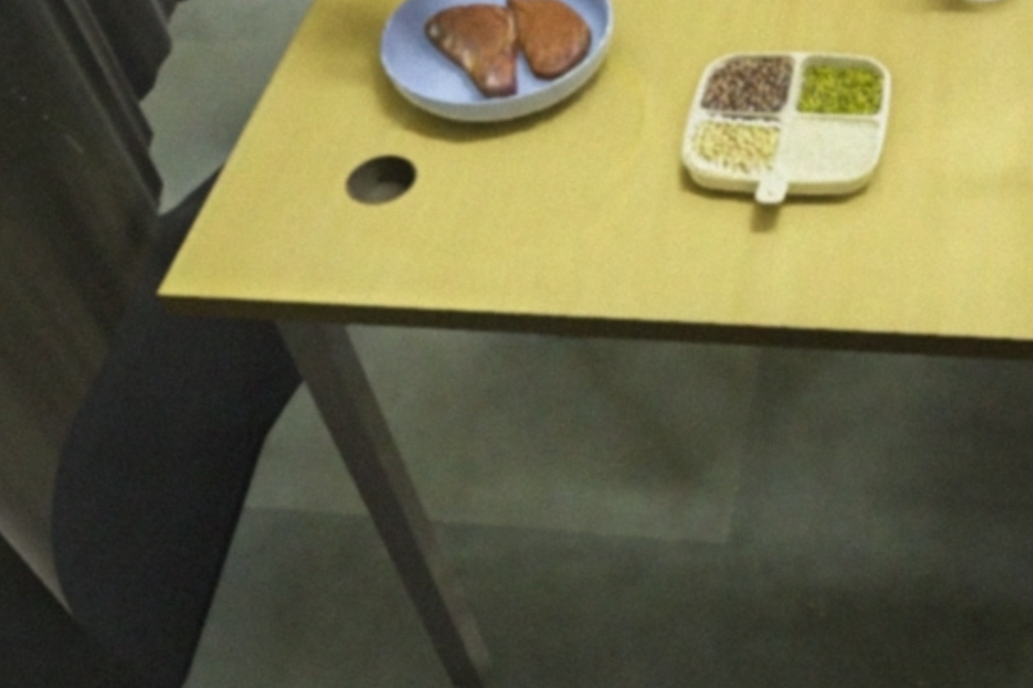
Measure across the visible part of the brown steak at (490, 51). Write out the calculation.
Real size ~ 7.5 cm
Edges: (439, 51), (519, 51)
Apparent size = 519 - 439 = 80 px
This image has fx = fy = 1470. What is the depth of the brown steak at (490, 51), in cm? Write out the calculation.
Depth = focal length * real size / apparent size = 1470 * 7.5 / 80 = 137.8 cm
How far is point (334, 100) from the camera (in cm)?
132.9
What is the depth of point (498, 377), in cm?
209.5
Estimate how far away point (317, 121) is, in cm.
131.3
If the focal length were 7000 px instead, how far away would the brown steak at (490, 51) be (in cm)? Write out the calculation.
Depth = focal length * real size / apparent size = 7000 * 7.5 / 80 = 656.2 cm
